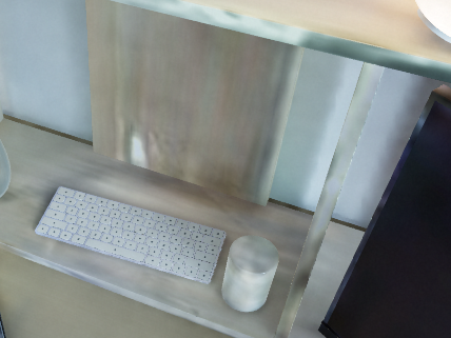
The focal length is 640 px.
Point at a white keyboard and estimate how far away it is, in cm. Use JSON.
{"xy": [171, 239], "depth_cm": 96.8}
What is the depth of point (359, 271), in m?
0.632
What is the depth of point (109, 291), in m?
0.938
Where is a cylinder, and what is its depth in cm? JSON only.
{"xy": [254, 262], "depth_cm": 83.3}
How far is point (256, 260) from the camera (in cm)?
83.6
